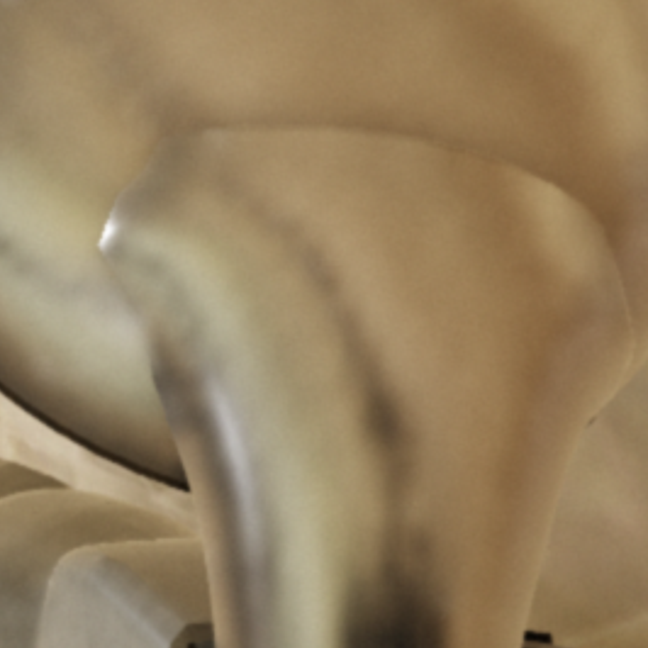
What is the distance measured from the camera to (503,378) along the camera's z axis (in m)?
0.125

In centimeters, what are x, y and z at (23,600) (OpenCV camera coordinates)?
(-9.4, 8.7, 47.2)

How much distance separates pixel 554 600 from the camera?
0.679m

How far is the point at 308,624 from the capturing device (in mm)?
120

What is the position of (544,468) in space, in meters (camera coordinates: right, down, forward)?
(0.018, 0.012, 0.127)

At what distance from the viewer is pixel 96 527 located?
490mm

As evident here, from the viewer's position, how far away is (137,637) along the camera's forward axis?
0.362 metres

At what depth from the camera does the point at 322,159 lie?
0.417 feet

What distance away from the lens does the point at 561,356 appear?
130 millimetres

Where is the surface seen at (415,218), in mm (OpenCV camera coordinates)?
(7, -9, 127)

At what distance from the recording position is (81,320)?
13.1 centimetres

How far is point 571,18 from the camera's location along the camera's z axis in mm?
149
